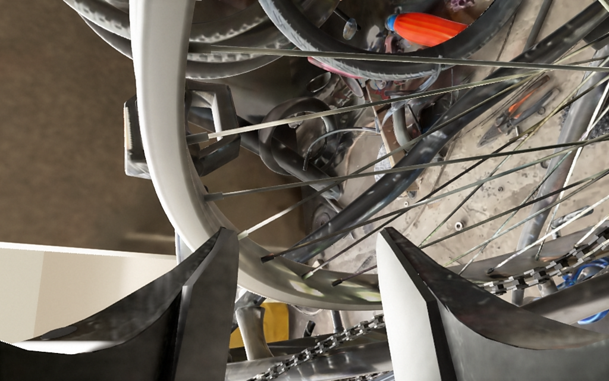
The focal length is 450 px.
the bicycle at (168, 90) lateral offset relative to the gripper	left 4.2cm
pixel (247, 338) separation from fingertips	28.5cm
pixel (389, 362) left or right of hand	right
fingertip-to-pixel (327, 380) distance	23.8cm
fingertip plane to the bicycle at (168, 90)	3.3cm
